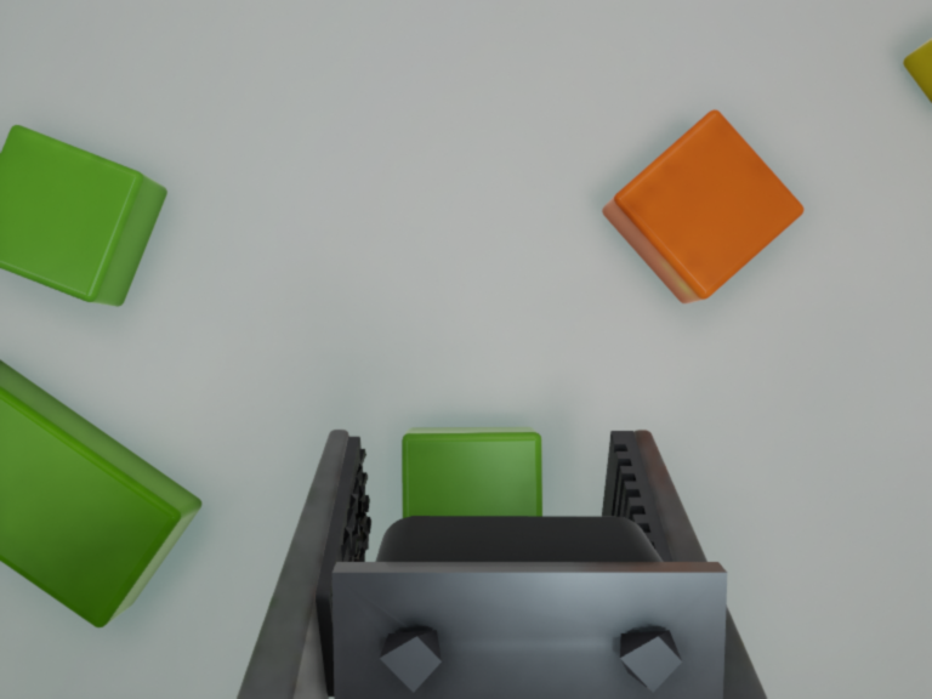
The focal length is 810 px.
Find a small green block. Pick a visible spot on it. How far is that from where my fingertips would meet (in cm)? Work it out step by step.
Where the fingertips would meet: at (489, 482), depth ~ 15.1 cm
Small green block: at (78, 203), depth ~ 16.5 cm
Ahead = object depth - fingertip depth = 16.5 - 15.1 = 1.4 cm
Right of the fingertips ~ -8.3 cm
Down from the fingertips ~ -5.5 cm
Distance = sqrt(ahead**2 + right**2 + down**2) = sqrt(1.4**2 + (-8.3)**2 + (-5.5)**2) = 10.1 cm
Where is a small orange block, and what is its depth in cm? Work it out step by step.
Pixel: (670, 202)
Edge pixels: (644, 261), (760, 158)
Span in pixels = sqrt((760 - 644)**2 + (261 - 158)**2) = 155 px
Physical span ~ 3.1 cm
Distance from the camera = focal length * physical span / span in pixels = 810 * 3.1 / 155 = 16.2 cm
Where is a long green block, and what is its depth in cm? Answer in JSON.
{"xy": [91, 511], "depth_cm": 16.4}
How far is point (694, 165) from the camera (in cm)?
16.7
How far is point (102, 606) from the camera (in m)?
0.164
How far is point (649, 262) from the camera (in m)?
0.179
